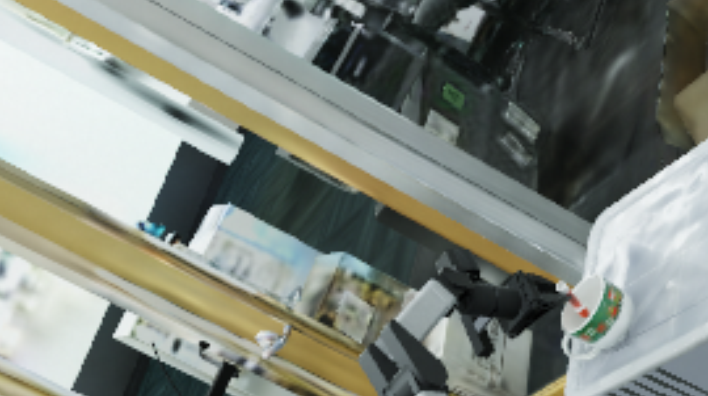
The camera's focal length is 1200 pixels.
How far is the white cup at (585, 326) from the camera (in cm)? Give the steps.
Real size ≈ 14.8 cm
Edges: (563, 348), (621, 291)
Size in the image = √((621 - 563)² + (348 - 291)²) = 81 px
Distance from the camera = focal length · real size / size in the image = 1200 · 14.8 / 81 = 219.3 cm
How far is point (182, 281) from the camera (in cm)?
302.6
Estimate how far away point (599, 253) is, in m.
2.381
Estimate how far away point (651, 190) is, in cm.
230.9
